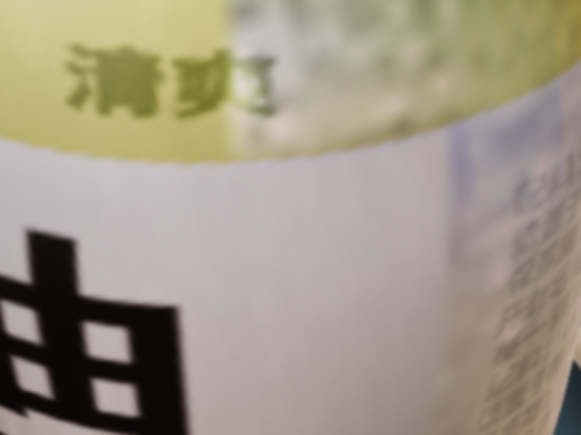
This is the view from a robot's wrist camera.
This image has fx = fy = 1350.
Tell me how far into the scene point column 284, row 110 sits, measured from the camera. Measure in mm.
about 84 mm

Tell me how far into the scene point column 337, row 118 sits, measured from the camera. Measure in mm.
about 85 mm

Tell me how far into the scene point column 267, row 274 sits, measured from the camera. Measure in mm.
about 89 mm

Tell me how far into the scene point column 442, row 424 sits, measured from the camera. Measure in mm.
about 106 mm

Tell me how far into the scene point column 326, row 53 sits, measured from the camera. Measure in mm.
about 83 mm

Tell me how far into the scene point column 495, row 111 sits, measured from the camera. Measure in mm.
about 90 mm

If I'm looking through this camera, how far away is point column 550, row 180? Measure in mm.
about 96 mm

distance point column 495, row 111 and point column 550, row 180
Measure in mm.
about 9 mm

